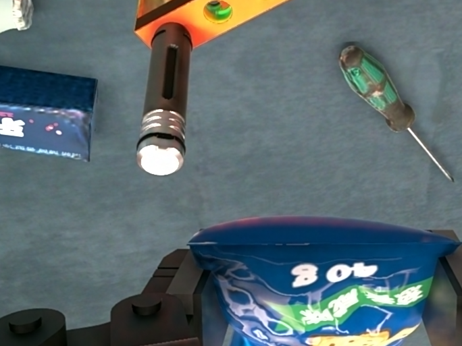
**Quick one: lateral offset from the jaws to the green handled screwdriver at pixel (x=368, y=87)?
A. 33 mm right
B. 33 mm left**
A.

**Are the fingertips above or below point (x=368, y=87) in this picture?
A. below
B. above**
A.

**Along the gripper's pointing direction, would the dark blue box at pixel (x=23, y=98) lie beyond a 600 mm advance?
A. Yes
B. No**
B.

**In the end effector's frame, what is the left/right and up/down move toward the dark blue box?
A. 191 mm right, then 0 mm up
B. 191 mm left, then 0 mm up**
B.

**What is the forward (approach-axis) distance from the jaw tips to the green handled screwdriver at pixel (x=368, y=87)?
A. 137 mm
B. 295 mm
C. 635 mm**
B.

